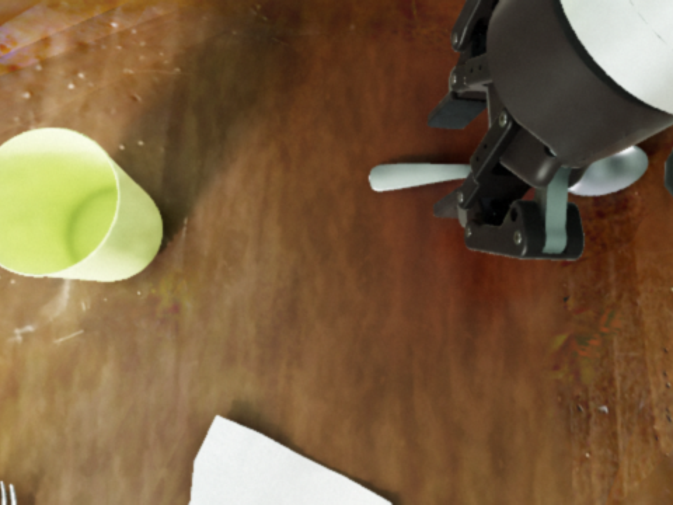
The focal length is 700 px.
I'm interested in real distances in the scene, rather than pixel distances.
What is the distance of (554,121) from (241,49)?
265mm

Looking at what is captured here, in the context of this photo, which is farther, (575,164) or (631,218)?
(631,218)

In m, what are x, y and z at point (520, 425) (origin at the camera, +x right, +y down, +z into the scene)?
(0.103, 0.096, 0.383)

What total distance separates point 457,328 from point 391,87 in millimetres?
153

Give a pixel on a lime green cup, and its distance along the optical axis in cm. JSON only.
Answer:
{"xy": [70, 184], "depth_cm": 41.9}

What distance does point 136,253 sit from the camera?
39.1 cm

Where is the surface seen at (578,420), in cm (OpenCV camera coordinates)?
(13.4, 9.3, 37.9)

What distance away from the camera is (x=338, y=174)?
16.64 inches

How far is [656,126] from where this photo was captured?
223 mm

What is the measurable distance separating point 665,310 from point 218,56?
12.23 inches

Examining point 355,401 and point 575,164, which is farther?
point 355,401

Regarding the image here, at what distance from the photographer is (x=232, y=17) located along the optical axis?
451mm

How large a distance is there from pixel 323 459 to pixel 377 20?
0.268 m

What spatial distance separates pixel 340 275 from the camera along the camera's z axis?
0.412 metres

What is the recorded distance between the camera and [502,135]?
0.279 metres

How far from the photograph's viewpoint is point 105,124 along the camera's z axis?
0.449 metres

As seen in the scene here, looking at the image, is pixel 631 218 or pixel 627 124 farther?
pixel 631 218

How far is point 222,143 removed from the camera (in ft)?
1.431
